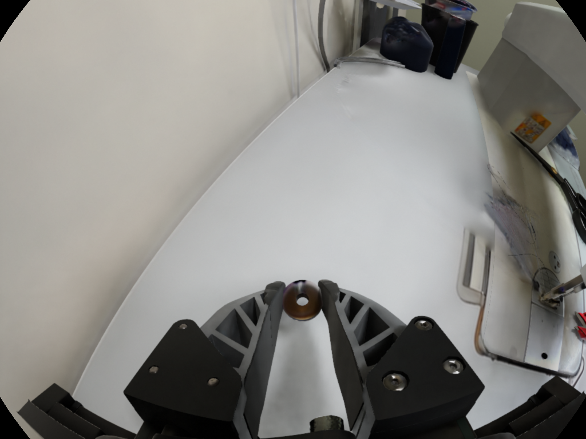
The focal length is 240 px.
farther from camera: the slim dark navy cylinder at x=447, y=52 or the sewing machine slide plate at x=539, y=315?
the slim dark navy cylinder
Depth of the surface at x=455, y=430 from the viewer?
27 millimetres
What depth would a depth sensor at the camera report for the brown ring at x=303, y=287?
115 millimetres
